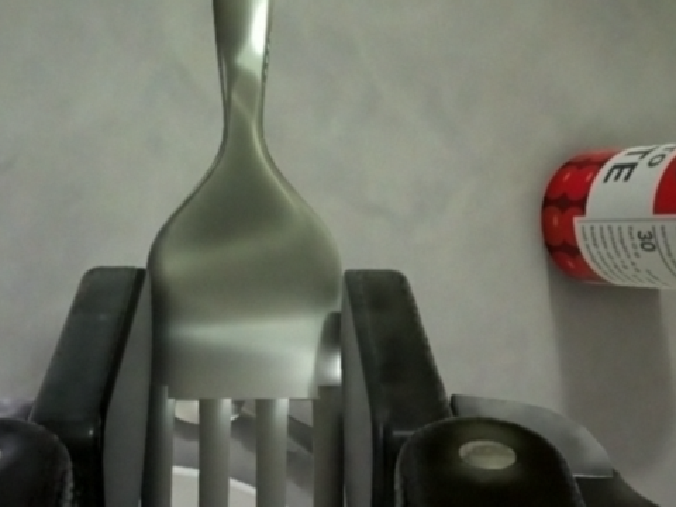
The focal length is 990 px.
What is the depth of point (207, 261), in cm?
11.7
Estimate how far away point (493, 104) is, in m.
0.390
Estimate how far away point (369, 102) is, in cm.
37.1
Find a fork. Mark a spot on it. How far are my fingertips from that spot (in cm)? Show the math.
Where the fingertips would meet: at (241, 343), depth ≈ 11.4 cm
Fork: at (223, 344), depth ≈ 11.5 cm
Forward = object depth - fingertip depth = 11.5 - 11.4 = 0.1 cm
Right of the fingertips ≈ -0.2 cm
Down from the fingertips ≈ 0.0 cm
Total distance = √(forward² + right² + down²) = √(0.1² + (-0.2)² + 0.0²) = 0.2 cm
